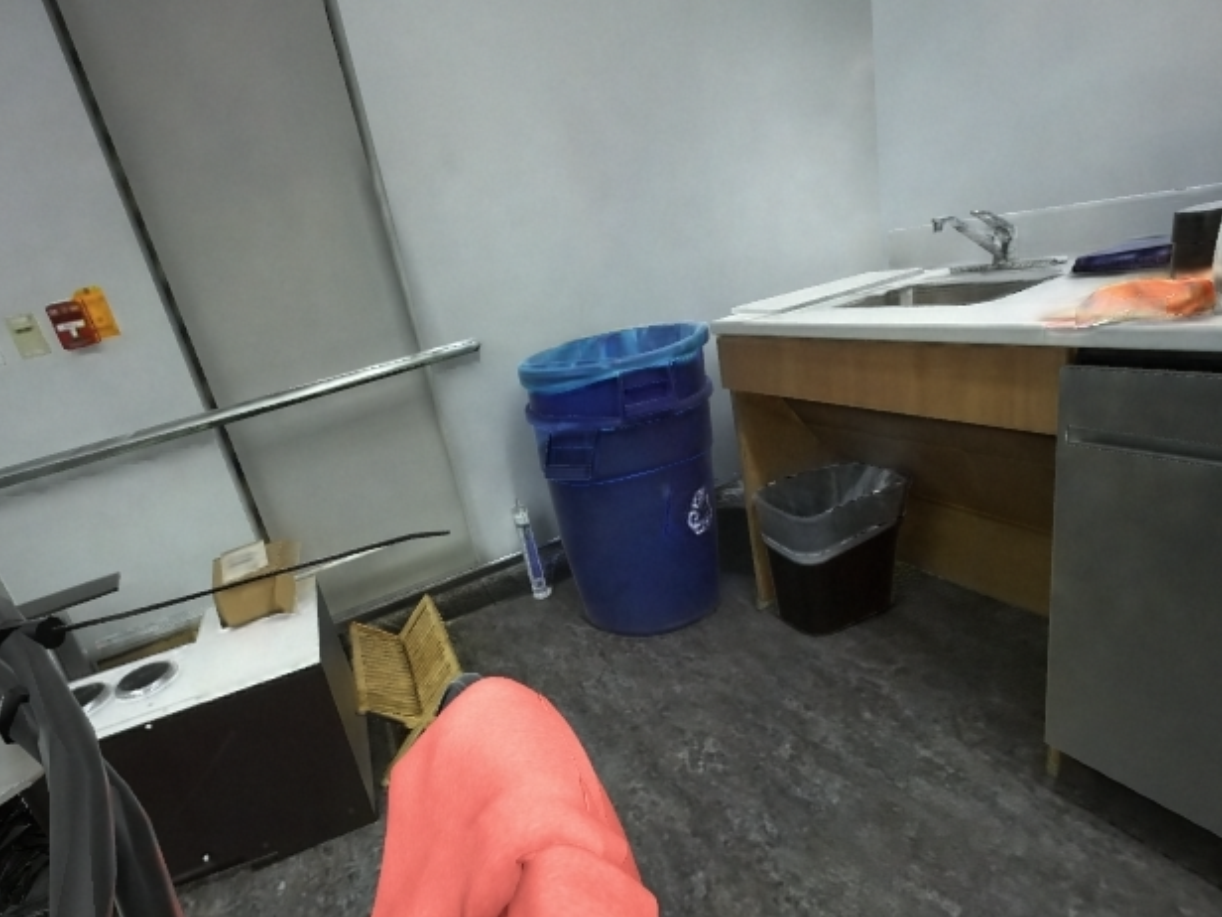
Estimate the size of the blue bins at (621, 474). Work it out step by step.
Physical size ≈ 100.1 cm
Endpoints: (612, 329), (633, 636)
Apparent size = √((633 - 612)² + (636 - 329)²) = 308 px
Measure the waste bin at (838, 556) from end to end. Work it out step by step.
Physical size ≈ 42.9 cm
Endpoints: (826, 466), (863, 616)
Apparent size = √((863 - 826)² + (616 - 466)²) = 154 px
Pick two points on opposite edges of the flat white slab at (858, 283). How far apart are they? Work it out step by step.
Physical size ≈ 48.9 cm
Endpoints: (747, 313), (921, 267)
Apparent size = √((921 - 747)² + (313 - 267)²) = 180 px
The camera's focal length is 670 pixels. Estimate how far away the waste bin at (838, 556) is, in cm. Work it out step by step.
Depth = focal length · physical size / apparent size = 670 · 42.9 / 154 = 186.6 cm
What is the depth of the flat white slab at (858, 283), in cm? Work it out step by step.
Depth = focal length · physical size / apparent size = 670 · 48.9 / 180 = 182.0 cm
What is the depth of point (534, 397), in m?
1.93
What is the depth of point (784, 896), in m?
1.18
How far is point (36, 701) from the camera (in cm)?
7.7
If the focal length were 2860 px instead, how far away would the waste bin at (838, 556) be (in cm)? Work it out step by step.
Depth = focal length · physical size / apparent size = 2860 · 42.9 / 154 = 796.7 cm
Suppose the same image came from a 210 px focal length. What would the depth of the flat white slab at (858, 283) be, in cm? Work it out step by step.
Depth = focal length · physical size / apparent size = 210 · 48.9 / 180 = 57.0 cm
